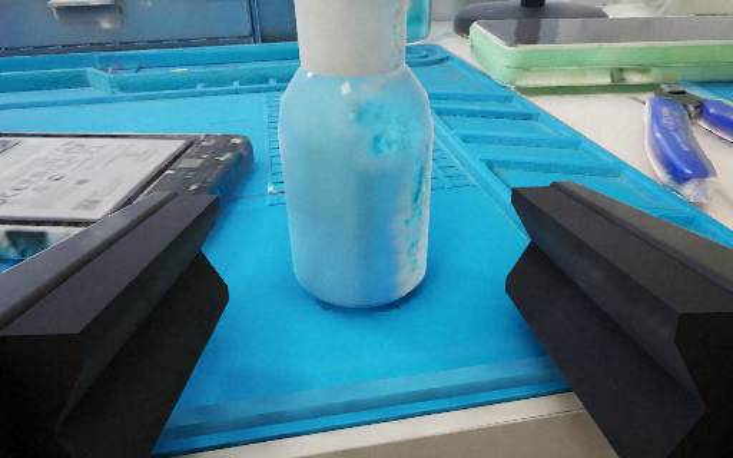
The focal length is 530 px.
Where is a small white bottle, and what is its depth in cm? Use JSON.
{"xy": [332, 139], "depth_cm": 9.6}
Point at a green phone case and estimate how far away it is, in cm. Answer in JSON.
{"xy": [619, 76], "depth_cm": 25.9}
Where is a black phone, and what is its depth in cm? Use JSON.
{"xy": [717, 33], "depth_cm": 27.2}
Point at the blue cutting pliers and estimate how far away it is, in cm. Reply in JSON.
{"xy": [687, 159], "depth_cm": 16.5}
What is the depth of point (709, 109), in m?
0.213
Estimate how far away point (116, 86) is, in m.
0.274
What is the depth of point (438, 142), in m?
0.205
